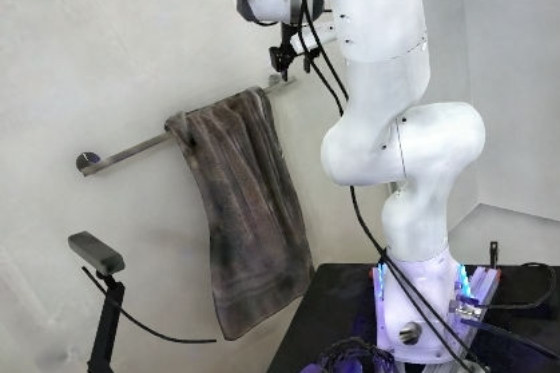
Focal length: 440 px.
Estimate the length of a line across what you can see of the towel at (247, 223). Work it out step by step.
Actual size ≈ 70.2 cm
Endpoints: (215, 103), (273, 315)
Size in the image = √((273 - 215)² + (315 - 103)²) = 220 px
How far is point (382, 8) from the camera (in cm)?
47.6
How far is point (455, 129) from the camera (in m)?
0.633
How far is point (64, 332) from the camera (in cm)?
113.2
